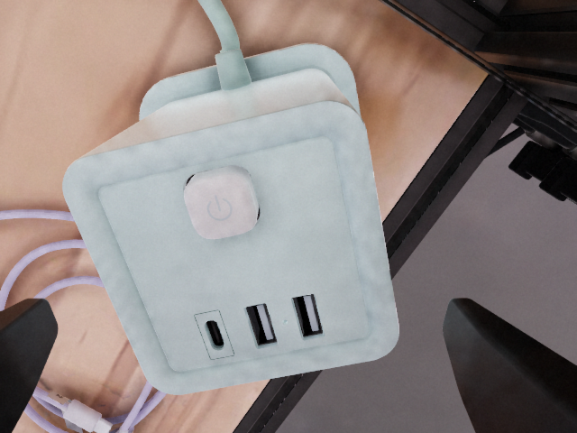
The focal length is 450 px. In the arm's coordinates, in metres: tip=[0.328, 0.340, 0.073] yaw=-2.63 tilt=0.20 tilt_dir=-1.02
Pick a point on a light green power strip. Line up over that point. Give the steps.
Light green power strip: at (220, 280)
Where the gripper would land: (252, 290)
Offset right in the picture ≈ -0.007 m
Offset up in the picture ≈ 0.003 m
Picture right, in the arm's axes = (cos(yaw), sin(yaw)) = (cos(-2.63), sin(-2.63)) = (-0.872, -0.490)
Picture up, in the arm's axes = (-sin(yaw), cos(yaw)) = (0.490, -0.872)
Move = offset right · picture right + offset up · picture up = -0.007 · (-0.872, -0.490) + 0.003 · (0.490, -0.872) = (0.008, 0.001) m
Target = tip + move = (0.328, 0.340) + (0.008, 0.001) = (0.336, 0.341) m
Length of the move = √(0.008² + 0.001²) = 0.008 m
Lined up before moving (within 0.02 m)? 0.008 < 0.02, so yes
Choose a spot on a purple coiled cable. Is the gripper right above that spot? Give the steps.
Purple coiled cable: at (84, 415)
Where the gripper would land: (252, 290)
Offset right in the picture ≈ -0.093 m
Offset up in the picture ≈ -0.118 m
Picture right, in the arm's axes = (cos(yaw), sin(yaw)) = (cos(-2.63), sin(-2.63)) = (-0.872, -0.490)
Picture up, in the arm's axes = (-sin(yaw), cos(yaw)) = (0.490, -0.872)
Move = offset right · picture right + offset up · picture up = -0.093 · (-0.872, -0.490) + (-0.118) · (0.490, -0.872) = (0.023, 0.148) m
Target = tip + move = (0.328, 0.340) + (0.023, 0.148) = (0.351, 0.488) m
Length of the move = √(0.023² + 0.148²) = 0.150 m
Lined up (within 0.02 m)? 0.150 ≥ 0.02, so no
